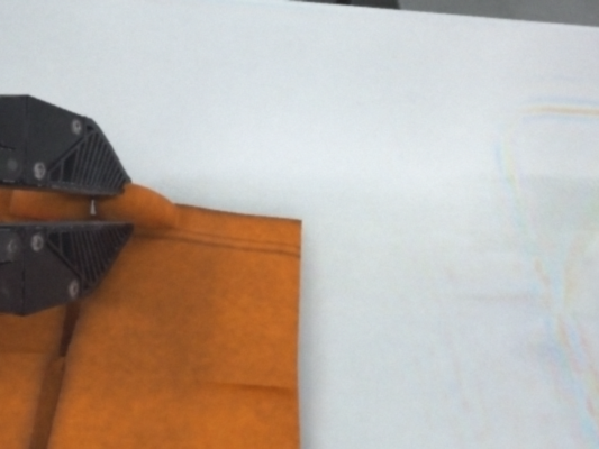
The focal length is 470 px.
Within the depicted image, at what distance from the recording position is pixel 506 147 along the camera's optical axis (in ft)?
0.868

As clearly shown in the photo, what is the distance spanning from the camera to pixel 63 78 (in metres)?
0.248

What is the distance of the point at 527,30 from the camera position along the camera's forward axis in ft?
1.090

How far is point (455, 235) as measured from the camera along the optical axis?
22.7cm

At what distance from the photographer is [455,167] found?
0.251 metres

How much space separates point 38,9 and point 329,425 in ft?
0.925

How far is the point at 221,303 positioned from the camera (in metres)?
0.178

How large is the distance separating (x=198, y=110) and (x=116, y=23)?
0.289ft

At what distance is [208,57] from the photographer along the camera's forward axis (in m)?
0.272

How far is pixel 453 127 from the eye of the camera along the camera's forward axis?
268mm

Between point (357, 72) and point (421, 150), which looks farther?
point (357, 72)

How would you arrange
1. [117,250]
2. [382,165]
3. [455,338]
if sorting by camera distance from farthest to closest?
[382,165] → [455,338] → [117,250]

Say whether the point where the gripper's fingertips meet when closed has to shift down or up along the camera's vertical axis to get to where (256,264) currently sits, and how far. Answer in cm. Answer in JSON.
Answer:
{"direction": "down", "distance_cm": 2.3}

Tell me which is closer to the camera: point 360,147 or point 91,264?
point 91,264

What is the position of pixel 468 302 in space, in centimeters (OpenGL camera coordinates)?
(7.3, -3.4, -20.7)

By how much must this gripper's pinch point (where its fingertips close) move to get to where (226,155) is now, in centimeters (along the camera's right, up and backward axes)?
(4.4, 2.8, -4.3)

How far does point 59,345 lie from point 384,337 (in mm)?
123

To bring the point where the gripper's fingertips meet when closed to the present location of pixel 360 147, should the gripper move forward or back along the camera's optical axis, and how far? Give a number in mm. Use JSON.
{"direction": "forward", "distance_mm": 58}

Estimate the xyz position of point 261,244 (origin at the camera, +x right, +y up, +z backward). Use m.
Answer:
(-0.016, -0.008, -0.196)

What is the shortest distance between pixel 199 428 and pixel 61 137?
10.2cm

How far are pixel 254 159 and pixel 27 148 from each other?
124 millimetres

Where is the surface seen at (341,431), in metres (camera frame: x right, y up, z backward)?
(0.015, -0.075, -0.171)

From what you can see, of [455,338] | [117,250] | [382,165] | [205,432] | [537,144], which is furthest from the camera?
[537,144]

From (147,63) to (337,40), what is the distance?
117 mm

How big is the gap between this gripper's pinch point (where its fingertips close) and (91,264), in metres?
0.040

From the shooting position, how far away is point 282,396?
0.541 ft

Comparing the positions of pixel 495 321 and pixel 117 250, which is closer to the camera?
pixel 117 250
